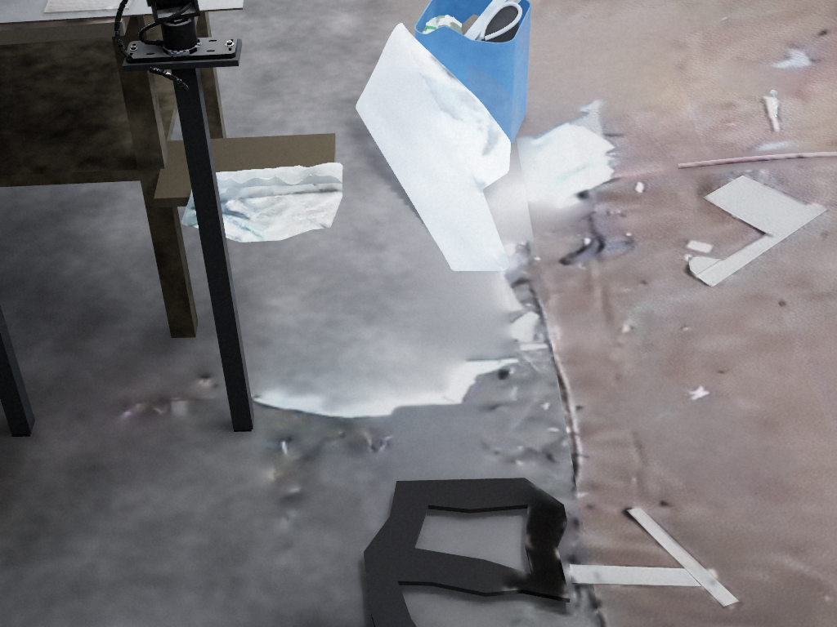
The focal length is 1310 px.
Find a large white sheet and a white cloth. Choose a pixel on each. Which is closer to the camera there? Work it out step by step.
Large white sheet: at (445, 132), depth ≈ 368.8 cm
White cloth: at (253, 196), depth ≈ 279.9 cm
Depths: 279.9 < 368.8
Answer: white cloth
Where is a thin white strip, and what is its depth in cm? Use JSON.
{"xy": [609, 571], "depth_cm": 264.6}
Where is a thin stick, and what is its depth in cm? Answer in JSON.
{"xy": [721, 161], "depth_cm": 382.8}
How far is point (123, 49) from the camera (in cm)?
233.6
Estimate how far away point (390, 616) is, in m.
2.53
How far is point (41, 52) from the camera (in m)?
3.40
